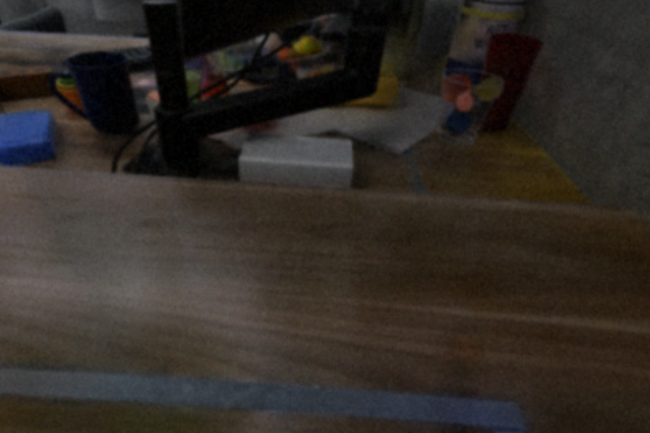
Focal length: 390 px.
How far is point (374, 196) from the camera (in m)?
0.42
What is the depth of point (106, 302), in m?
0.30
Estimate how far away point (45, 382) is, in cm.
25.1
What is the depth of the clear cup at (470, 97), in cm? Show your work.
Physical span ~ 11.8 cm
Edge pixels: (465, 146), (474, 69)
Apparent span = sqrt((474 - 465)**2 + (146 - 69)**2) = 78 px
Distance = focal length * physical span / apparent span = 390 * 11.8 / 78 = 59.0 cm
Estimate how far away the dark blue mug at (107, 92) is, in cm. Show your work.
Physical span ~ 11.3 cm
Edge pixels: (62, 102), (133, 87)
Apparent span = sqrt((133 - 62)**2 + (102 - 87)**2) = 73 px
Distance = focal length * physical span / apparent span = 390 * 11.3 / 73 = 60.4 cm
